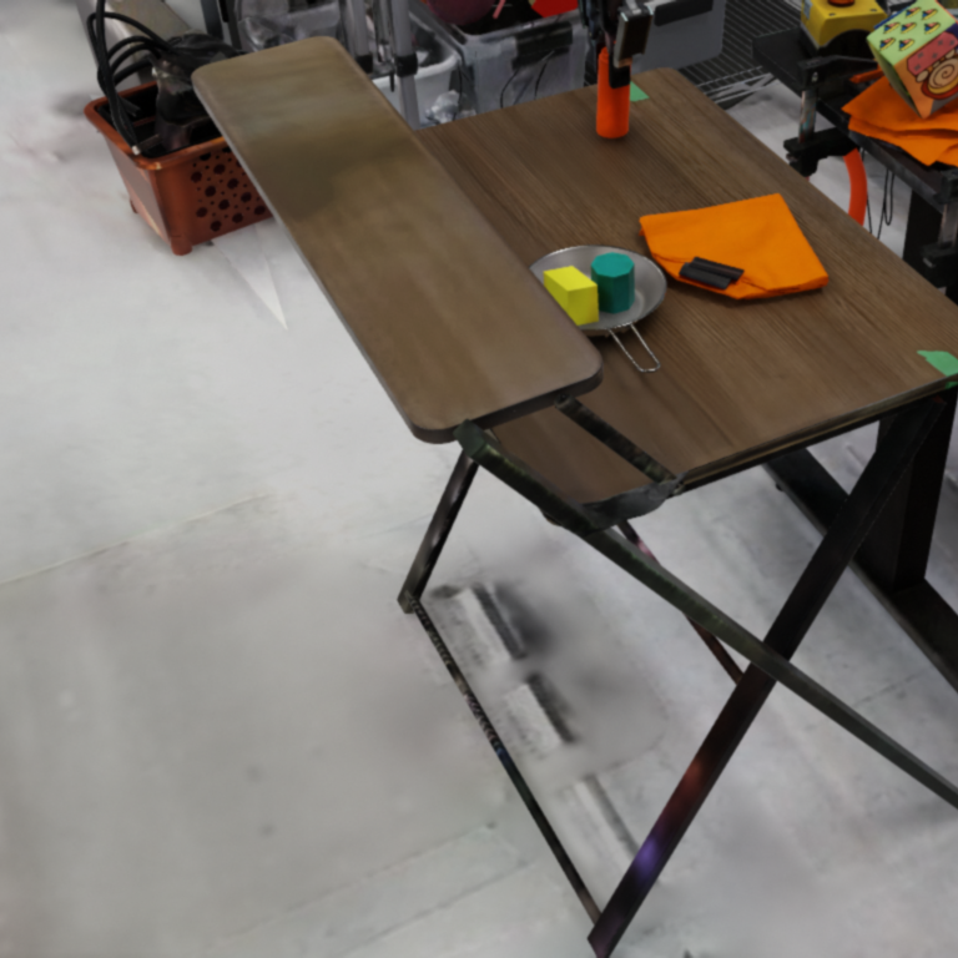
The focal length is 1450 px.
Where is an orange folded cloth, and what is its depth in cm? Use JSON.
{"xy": [716, 245], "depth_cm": 137.7}
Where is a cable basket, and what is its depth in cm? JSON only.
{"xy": [175, 145], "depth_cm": 261.6}
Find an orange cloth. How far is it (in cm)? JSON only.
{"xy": [937, 139], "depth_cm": 147.6}
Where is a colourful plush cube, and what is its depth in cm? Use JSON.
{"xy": [942, 74], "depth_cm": 145.9}
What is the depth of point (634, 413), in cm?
122.6
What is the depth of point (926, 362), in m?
1.27
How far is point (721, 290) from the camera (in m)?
1.33
